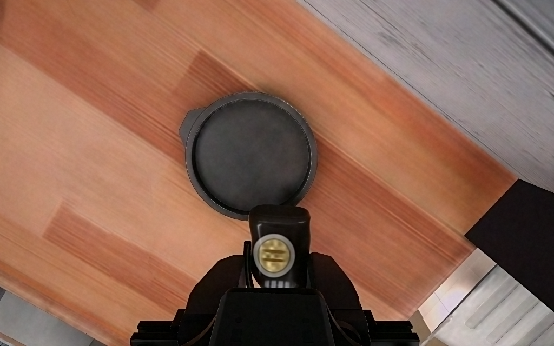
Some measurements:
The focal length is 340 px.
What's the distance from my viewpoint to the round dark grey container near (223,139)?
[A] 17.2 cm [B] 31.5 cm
[A]
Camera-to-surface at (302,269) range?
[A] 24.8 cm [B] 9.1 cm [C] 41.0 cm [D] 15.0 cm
[D]
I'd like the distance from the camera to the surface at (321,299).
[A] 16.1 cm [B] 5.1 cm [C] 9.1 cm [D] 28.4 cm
[C]
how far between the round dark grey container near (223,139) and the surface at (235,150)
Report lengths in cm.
0.8 cm.
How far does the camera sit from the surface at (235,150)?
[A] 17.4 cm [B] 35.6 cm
[A]
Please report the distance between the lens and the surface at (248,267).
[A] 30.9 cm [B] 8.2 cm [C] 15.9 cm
[C]
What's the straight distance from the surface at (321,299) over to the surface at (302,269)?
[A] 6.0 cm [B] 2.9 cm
[A]
